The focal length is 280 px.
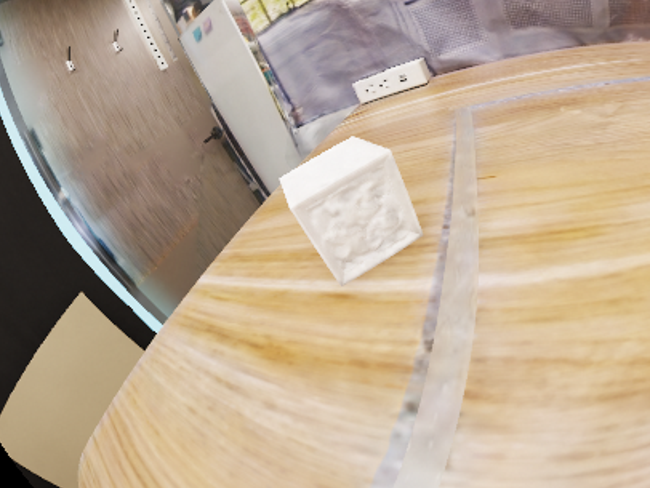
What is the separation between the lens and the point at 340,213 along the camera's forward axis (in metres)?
0.131

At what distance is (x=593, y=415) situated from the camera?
45 millimetres

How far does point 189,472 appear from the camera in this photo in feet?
0.307

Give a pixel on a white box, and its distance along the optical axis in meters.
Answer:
(369, 87), 0.472 meters

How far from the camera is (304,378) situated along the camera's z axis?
0.115 meters

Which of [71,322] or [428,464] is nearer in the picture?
[428,464]

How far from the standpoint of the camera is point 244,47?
1202 millimetres

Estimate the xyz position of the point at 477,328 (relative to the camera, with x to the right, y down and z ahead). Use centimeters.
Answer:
(5.6, 3.3, 9.2)

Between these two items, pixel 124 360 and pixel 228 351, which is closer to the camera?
pixel 228 351

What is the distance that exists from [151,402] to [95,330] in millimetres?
1194

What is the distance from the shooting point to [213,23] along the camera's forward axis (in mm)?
1140

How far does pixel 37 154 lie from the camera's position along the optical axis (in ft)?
2.425

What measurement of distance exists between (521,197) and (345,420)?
0.139 metres

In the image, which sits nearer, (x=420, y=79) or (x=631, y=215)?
(x=631, y=215)

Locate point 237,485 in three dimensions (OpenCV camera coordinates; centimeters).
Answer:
(-3.7, 9.9, 8.3)

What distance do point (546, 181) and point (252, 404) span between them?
0.634 feet

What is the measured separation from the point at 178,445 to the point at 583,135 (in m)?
0.316

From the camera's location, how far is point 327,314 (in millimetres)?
139

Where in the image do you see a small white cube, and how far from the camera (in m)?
(348, 218), 0.132 m
